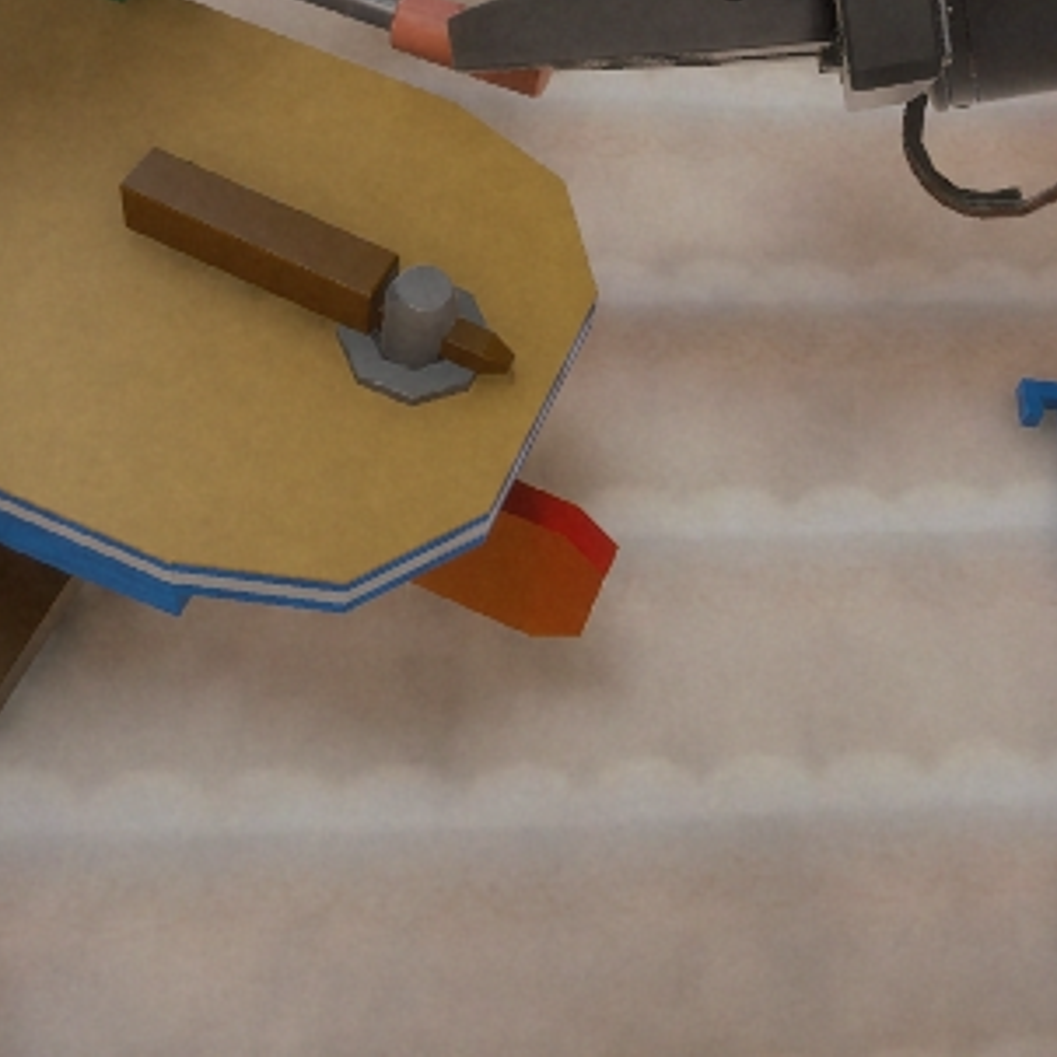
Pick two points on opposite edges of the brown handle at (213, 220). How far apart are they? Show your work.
True size ≈ 5.2 cm
Endpoints: (122, 180), (384, 295)
Size in the image = √((384 − 122)² + (295 − 180)²) = 286 px
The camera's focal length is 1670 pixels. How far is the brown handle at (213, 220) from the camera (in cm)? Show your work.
Depth = focal length × true size / size in the image = 1670 × 5.2 / 286 = 30.4 cm
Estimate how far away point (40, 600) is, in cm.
40.1
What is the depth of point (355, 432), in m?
0.291
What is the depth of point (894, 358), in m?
0.488
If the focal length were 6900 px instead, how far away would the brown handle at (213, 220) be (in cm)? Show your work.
Depth = focal length × true size / size in the image = 6900 × 5.2 / 286 = 125.5 cm
